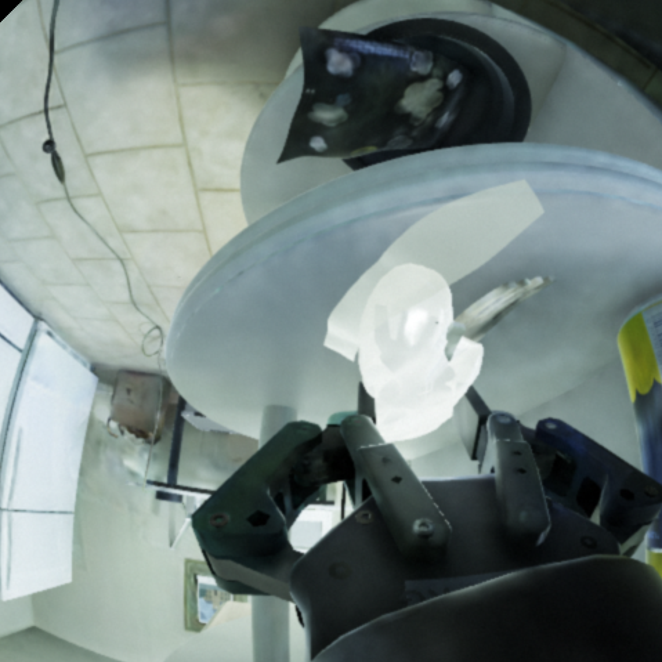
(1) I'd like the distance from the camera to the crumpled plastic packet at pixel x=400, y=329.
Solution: ~91 mm
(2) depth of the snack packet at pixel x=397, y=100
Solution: ~225 mm
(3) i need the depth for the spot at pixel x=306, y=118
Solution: ~221 mm
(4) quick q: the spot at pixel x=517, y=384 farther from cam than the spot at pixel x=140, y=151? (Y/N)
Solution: N
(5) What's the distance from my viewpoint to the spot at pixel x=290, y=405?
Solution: ~275 mm
